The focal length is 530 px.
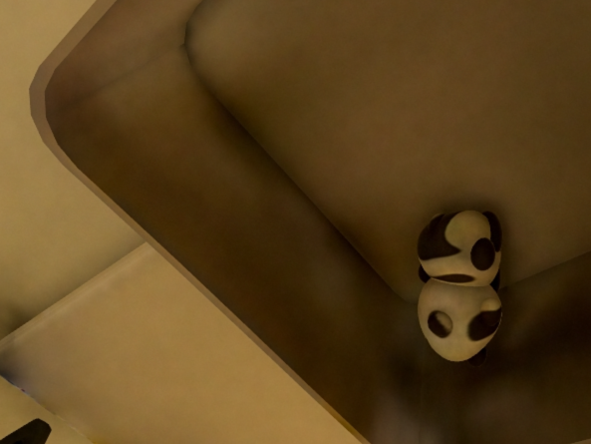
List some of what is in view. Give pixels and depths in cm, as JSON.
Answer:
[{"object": "black white panda figurine", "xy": [452, 311], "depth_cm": 19.1}]

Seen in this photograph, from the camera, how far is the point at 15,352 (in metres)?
0.317

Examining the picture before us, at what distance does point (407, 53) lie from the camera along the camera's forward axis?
0.173 metres

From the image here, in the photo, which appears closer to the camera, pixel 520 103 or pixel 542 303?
pixel 520 103

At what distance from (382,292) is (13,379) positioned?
23.1cm

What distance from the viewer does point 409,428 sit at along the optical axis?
0.667 ft

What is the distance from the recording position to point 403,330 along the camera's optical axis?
0.754 feet

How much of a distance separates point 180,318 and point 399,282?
0.104 metres

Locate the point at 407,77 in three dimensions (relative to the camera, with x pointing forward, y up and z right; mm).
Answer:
(178, 50, 39)

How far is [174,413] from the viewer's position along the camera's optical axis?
0.312 m

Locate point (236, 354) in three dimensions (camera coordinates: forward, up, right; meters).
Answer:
(0.266, -0.063, -0.027)

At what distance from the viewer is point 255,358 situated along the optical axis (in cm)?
26.4

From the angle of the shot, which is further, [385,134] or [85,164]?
[385,134]

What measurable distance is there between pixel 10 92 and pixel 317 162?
136 mm

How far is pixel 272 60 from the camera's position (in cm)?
18.8

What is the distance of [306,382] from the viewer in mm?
181

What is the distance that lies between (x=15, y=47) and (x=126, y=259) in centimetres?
10.1

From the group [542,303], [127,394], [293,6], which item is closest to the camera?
[293,6]
